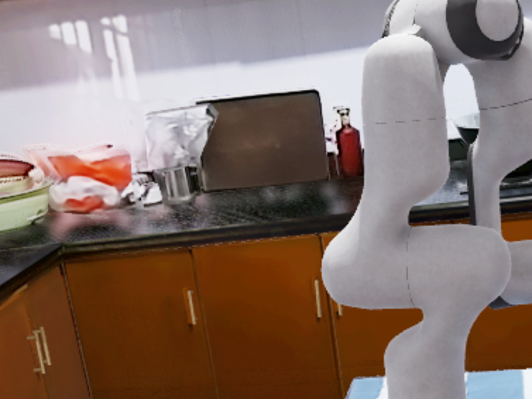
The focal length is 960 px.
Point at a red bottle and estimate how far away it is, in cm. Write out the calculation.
Location: (346, 140)
Edges: (342, 107), (352, 177)
Size in the image = √((352 − 342)² + (177 − 107)²) = 71 px
Real size ≈ 23.4 cm
Depth = focal length × real size ÷ size in the image = 960 × 23.4 ÷ 71 = 316.4 cm
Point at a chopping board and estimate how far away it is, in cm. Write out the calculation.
Location: (313, 165)
Edges: (257, 93), (266, 187)
Size in the image = √((266 − 257)² + (187 − 93)²) = 94 px
Real size ≈ 31.9 cm
Depth = focal length × real size ÷ size in the image = 960 × 31.9 ÷ 94 = 325.8 cm
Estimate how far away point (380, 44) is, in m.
1.212
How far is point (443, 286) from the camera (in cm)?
124.6
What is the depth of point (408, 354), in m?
1.291
